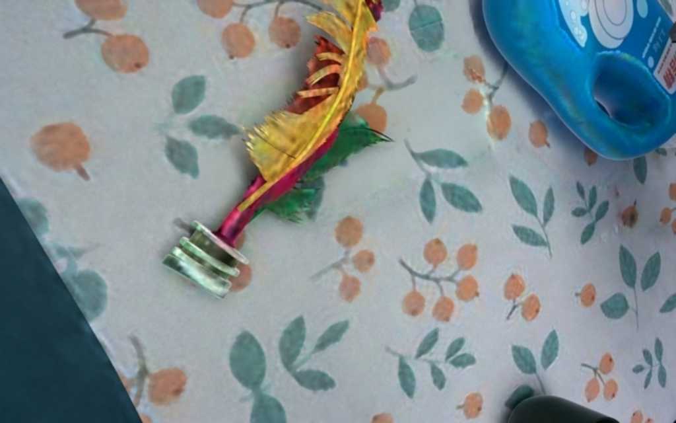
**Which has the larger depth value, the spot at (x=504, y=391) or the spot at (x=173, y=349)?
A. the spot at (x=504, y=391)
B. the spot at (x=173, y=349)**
A

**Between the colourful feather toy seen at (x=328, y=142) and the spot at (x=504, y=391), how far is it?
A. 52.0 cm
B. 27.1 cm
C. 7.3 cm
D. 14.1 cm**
B

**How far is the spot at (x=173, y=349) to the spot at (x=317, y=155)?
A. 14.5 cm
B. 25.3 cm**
A

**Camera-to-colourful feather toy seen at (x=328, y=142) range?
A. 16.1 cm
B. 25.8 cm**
B

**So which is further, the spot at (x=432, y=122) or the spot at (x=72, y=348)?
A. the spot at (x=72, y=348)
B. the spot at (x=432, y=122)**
B

